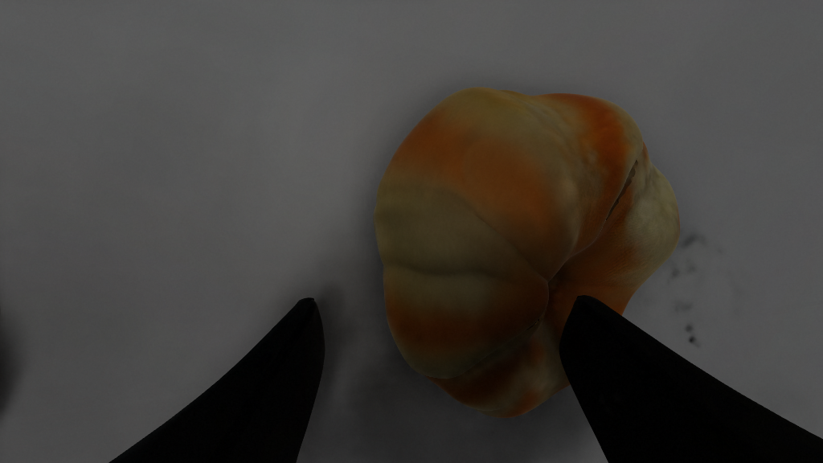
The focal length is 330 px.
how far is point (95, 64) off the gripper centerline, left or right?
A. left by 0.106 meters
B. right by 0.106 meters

A

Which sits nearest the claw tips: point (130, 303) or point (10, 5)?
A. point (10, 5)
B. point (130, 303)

B

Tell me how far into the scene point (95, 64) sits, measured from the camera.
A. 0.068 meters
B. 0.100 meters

B

